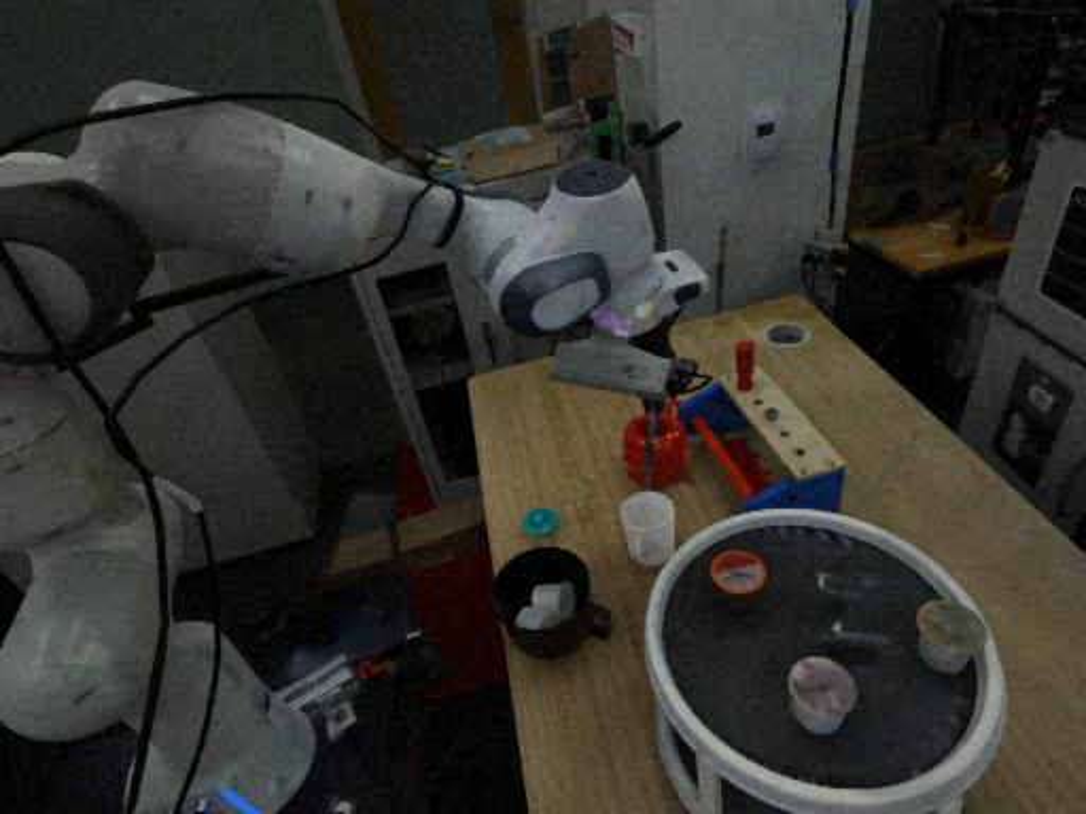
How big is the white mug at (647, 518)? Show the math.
Physical size ≈ 10.3 cm
Edges: (647, 491), (647, 565)
Size in pixels = 565 − 491 = 74 px
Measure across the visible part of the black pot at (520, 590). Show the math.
Physical size ≈ 14.4 cm
Edges: (521, 552), (574, 652)
Size in pixels = √((574 − 521)² + (652 − 552)²) = 113 px
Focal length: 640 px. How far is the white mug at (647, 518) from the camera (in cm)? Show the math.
Distance from the camera = focal length × physical size ÷ size in pixels = 640 × 10.3 ÷ 74 = 89.1 cm
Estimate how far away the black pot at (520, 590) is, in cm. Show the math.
Distance from the camera = focal length × physical size ÷ size in pixels = 640 × 14.4 ÷ 113 = 81.6 cm
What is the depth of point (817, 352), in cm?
123.1
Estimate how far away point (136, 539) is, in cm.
58.5
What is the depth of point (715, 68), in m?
1.517
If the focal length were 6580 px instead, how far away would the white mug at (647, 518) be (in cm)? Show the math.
Distance from the camera = focal length × physical size ÷ size in pixels = 6580 × 10.3 ÷ 74 = 915.9 cm
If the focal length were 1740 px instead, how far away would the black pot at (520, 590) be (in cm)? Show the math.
Distance from the camera = focal length × physical size ÷ size in pixels = 1740 × 14.4 ÷ 113 = 221.7 cm
